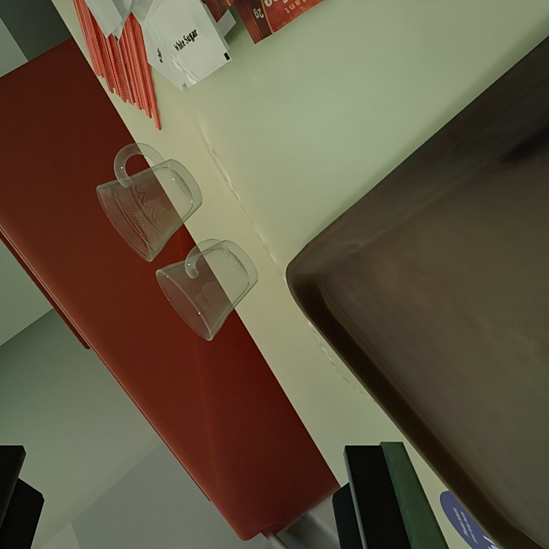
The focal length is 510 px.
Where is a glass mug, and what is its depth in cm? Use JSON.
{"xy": [154, 218], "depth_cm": 45.5}
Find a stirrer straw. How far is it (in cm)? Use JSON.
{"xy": [146, 101], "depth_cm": 44.4}
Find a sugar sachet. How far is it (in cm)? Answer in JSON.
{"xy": [182, 29], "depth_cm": 27.0}
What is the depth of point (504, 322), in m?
0.26
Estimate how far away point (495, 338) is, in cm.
27.6
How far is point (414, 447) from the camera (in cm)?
40.5
